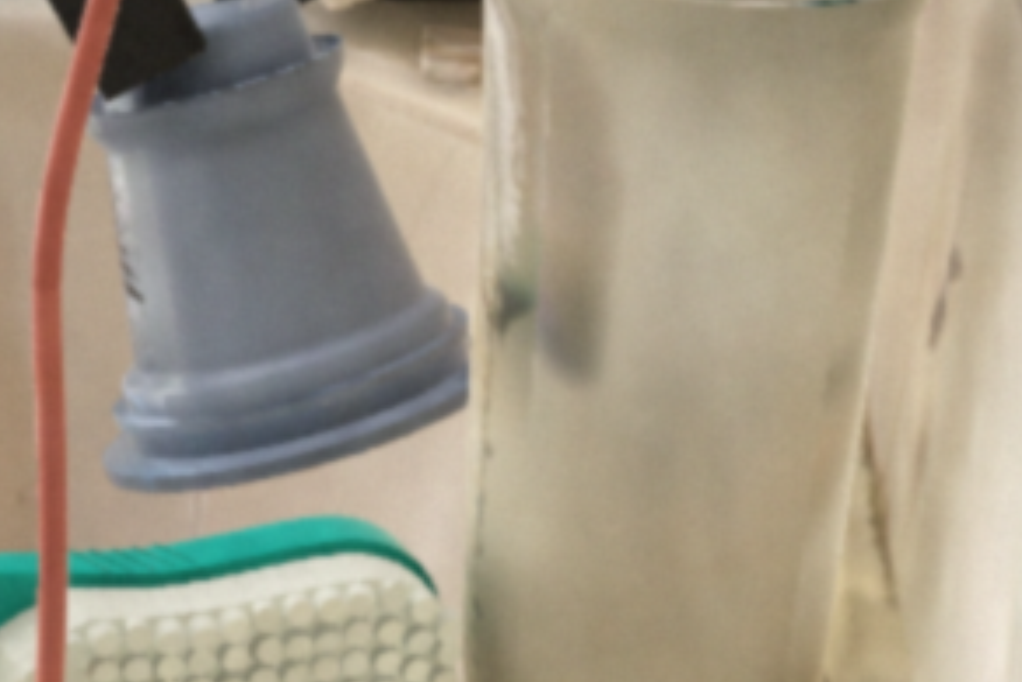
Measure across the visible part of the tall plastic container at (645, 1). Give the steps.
True size ≈ 8.1 cm
Edges: (472, 297), (871, 353)
Apparent size = √((871 - 472)² + (353 - 297)²) = 403 px
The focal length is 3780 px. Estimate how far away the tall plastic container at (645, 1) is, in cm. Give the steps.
Depth = focal length · true size / apparent size = 3780 · 8.1 / 403 = 76.0 cm
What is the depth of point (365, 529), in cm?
77.6
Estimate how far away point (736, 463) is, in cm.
75.1
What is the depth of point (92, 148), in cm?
117.2
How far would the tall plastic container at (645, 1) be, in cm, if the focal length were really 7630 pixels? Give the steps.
Depth = focal length · true size / apparent size = 7630 · 8.1 / 403 = 153.4 cm
